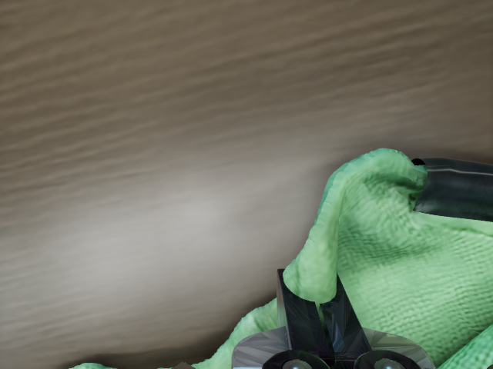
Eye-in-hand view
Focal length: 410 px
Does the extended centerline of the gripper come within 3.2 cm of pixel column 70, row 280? Nope.
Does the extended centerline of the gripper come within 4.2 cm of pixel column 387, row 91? Nope.
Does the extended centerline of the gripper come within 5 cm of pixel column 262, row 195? Yep.
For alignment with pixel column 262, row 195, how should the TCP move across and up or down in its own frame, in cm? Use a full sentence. Aligning the claw with pixel column 262, row 195 in the tool frame takes 1.1 cm to the left and 2.6 cm up.
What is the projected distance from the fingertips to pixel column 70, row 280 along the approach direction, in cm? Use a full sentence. The fingertips would come level with pixel column 70, row 280 after a forward move of 1.4 cm.
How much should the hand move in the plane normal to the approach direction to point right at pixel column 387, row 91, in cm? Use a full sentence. To line the gripper up with pixel column 387, row 91 in its own frame, it should move 2.3 cm to the right and 5.6 cm up.
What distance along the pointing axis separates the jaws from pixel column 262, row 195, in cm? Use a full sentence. To be level with pixel column 262, row 195, the gripper must still advance 1.4 cm.
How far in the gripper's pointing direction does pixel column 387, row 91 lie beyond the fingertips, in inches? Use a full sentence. In the gripper's forward direction, the gap from the tips to pixel column 387, row 91 measures 0.5 in.
